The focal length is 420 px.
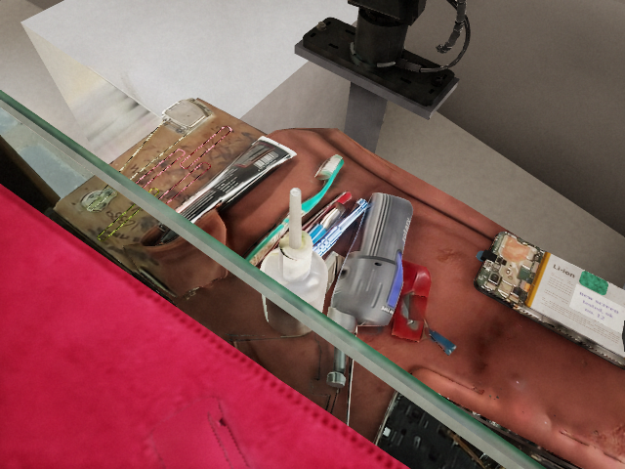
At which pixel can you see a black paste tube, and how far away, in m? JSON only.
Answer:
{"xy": [273, 152], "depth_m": 0.438}

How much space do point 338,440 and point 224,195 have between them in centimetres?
31.8

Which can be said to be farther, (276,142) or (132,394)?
(276,142)

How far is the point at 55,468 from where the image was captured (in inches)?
4.57

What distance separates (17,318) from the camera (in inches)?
5.44

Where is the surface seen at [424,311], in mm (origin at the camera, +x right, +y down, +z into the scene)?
(99, 68, 367)

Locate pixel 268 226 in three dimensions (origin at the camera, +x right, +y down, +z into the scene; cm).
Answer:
(-4.4, -0.8, 40.9)

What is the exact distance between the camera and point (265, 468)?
11.8 centimetres

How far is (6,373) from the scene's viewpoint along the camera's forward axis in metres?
0.129

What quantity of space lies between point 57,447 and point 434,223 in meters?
0.364

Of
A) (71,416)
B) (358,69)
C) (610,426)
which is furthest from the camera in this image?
(358,69)

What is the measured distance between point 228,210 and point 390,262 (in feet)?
0.554

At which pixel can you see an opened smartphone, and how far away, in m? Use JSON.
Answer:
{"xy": [518, 270], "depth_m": 0.386}

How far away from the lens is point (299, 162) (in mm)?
454

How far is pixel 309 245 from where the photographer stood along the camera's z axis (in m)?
0.275

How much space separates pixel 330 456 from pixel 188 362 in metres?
0.052

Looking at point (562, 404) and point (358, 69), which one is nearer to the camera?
point (562, 404)

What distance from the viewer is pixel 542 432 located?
1.045ft

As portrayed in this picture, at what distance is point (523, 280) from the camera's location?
1.244ft
